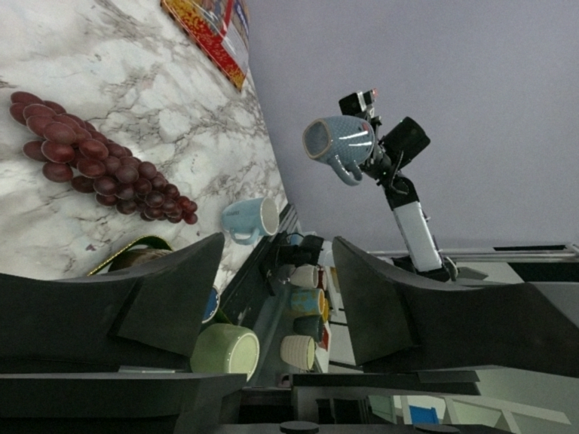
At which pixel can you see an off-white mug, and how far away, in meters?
(308, 276), 0.683 meters

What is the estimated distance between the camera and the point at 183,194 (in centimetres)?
34.3

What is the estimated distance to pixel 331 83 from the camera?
23.87 inches

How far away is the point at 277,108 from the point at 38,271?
0.701m

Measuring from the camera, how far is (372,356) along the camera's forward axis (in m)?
0.084

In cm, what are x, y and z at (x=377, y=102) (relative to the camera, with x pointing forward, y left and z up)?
(60.0, -27.8, 36.2)

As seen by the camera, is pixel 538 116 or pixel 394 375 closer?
pixel 394 375

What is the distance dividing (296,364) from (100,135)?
701 mm

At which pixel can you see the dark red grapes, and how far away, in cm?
[106,157], 21.3 cm

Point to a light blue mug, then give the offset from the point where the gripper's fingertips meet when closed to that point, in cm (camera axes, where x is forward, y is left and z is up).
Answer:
(252, 211), offset (23.6, 6.5, 2.2)

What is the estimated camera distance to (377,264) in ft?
0.299

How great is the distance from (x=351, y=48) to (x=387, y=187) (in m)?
0.456

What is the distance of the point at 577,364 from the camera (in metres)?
0.029

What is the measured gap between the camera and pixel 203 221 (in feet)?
1.239

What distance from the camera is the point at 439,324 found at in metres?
0.052

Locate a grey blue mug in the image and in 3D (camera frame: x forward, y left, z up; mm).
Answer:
(345, 142), at (228, -68, 90)

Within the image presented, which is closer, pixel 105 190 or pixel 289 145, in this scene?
pixel 105 190

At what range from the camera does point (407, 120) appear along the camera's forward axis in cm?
36.5

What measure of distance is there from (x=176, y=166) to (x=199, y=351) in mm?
318

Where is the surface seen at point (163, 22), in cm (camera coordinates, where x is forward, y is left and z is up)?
(33.7, 22.5, 34.7)

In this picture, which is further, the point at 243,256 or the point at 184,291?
the point at 243,256

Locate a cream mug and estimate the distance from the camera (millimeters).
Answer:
(298, 349), 589 millimeters
